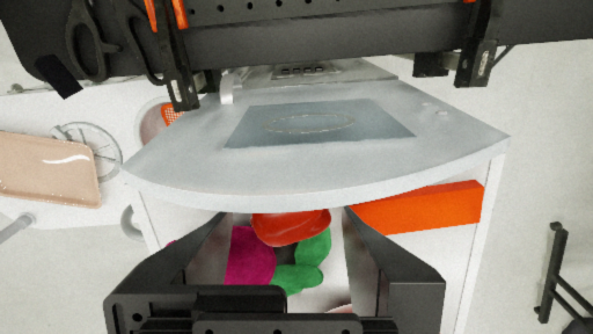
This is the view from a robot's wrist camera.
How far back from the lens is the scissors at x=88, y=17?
0.263 metres, roughly.
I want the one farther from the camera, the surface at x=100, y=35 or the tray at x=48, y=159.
It's the tray at x=48, y=159.
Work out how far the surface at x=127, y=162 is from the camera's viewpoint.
That's 0.189 metres.
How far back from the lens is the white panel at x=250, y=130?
About 0.230 metres.
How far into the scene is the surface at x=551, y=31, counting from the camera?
The depth is 0.279 metres.
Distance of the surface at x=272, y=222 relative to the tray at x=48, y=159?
Approximately 0.626 metres.
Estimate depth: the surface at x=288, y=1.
0.256 metres or so.
